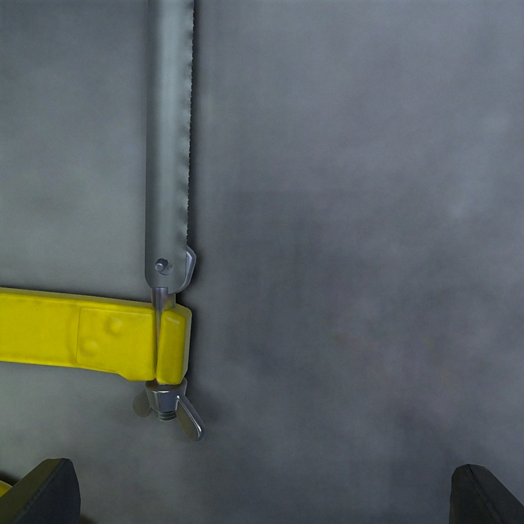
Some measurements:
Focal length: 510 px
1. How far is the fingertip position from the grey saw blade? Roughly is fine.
7 centimetres.
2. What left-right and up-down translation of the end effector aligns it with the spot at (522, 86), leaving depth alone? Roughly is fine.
Right 6 centimetres and up 6 centimetres.
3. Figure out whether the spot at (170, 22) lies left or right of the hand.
Left.
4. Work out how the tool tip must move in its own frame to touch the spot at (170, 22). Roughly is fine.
Left 2 centimetres, up 8 centimetres and forward 6 centimetres.
